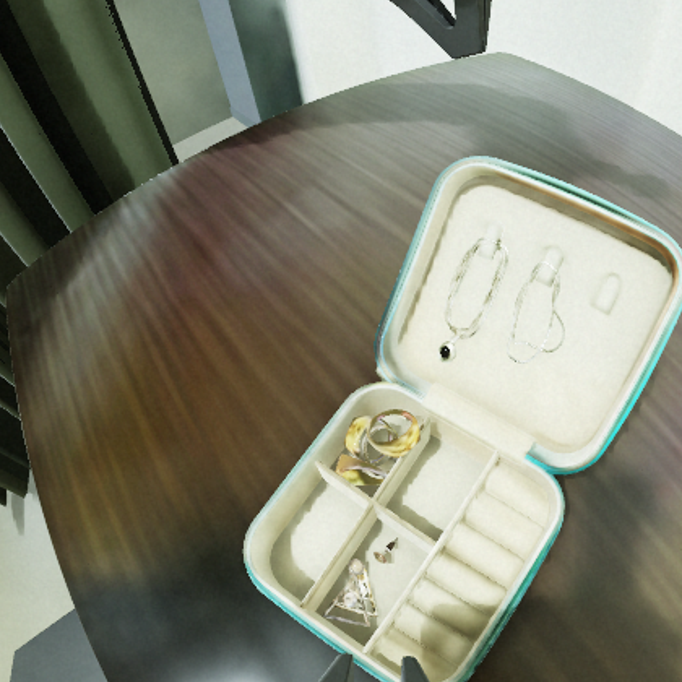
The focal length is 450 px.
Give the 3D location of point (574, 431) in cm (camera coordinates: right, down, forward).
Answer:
(9.0, 3.2, 15.7)

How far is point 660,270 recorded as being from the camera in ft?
0.445

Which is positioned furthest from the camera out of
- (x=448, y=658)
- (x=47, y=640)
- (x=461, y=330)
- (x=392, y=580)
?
(x=47, y=640)

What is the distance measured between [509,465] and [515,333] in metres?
0.052

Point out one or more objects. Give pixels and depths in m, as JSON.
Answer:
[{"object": "silver necklace", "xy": [448, 354], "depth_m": 0.182}]

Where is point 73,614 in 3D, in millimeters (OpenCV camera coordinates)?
(-511, 457, 622)

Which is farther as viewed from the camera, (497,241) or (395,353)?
(395,353)

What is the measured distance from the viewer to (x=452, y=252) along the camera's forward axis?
0.179 meters

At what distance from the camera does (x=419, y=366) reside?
0.191 meters

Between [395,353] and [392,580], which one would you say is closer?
[392,580]

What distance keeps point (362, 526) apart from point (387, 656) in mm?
49

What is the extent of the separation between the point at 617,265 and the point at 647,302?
0.017m

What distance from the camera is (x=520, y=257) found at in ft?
0.539

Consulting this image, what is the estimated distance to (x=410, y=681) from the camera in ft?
0.225

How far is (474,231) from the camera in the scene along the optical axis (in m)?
0.173

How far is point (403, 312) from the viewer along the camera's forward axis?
0.188 m

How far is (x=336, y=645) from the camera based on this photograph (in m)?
0.129

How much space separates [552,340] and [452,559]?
0.091 meters
